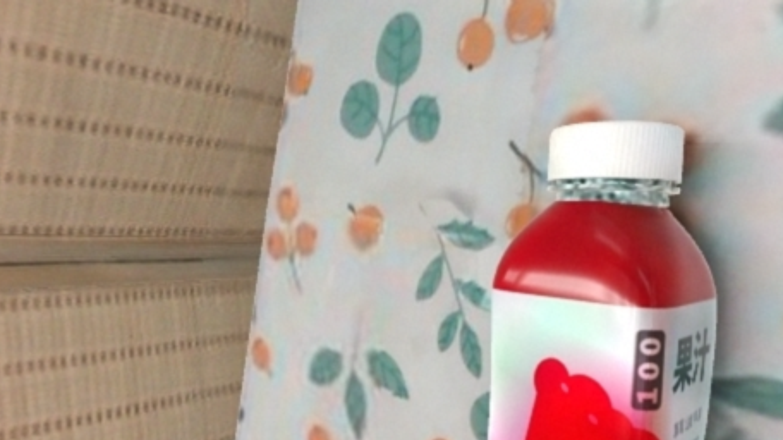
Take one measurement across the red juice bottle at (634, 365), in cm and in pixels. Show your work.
Actual size ~ 6.9 cm
Endpoints: (491, 362), (712, 368)
Size in the image = sqrt((712 - 491)**2 + (368 - 362)**2) = 221 px
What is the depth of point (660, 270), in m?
0.16
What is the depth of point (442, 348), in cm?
28.1
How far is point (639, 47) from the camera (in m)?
0.21
